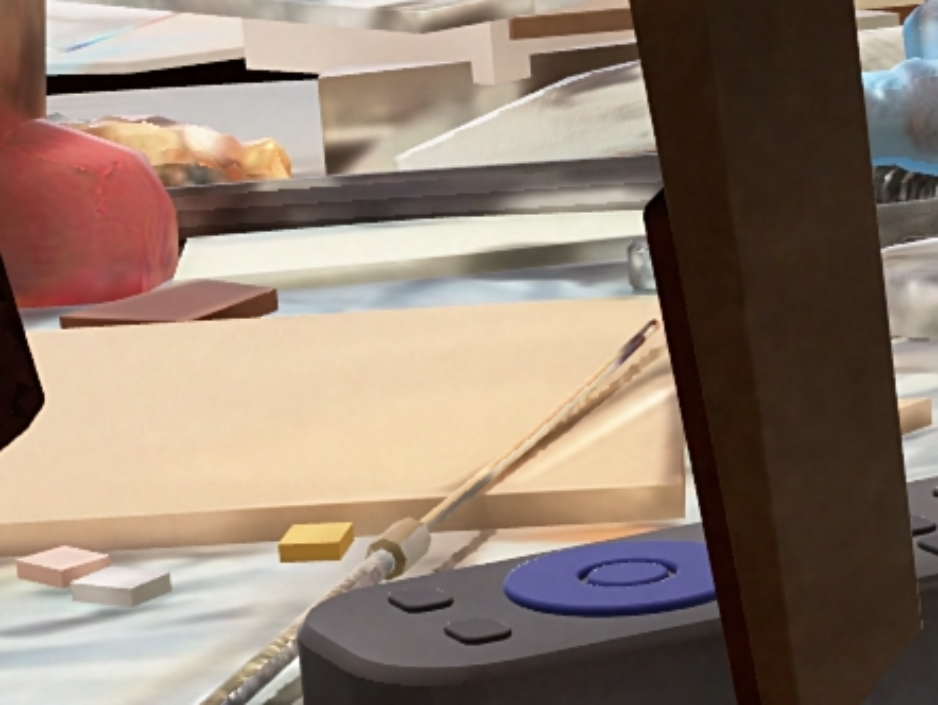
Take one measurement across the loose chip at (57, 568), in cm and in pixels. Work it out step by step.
Actual size ≈ 1.3 cm
Edge pixels: (19, 578), (108, 556)
Size in the image = √((108 - 19)² + (578 - 556)²) = 92 px
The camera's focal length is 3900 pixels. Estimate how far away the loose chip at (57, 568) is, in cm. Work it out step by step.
Depth = focal length × actual size / size in the image = 3900 × 1.3 / 92 = 55.1 cm
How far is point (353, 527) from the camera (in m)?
0.558
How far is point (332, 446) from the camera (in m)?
0.592
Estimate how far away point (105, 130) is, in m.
0.810
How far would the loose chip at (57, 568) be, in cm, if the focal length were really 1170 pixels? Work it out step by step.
Depth = focal length × actual size / size in the image = 1170 × 1.3 / 92 = 16.5 cm
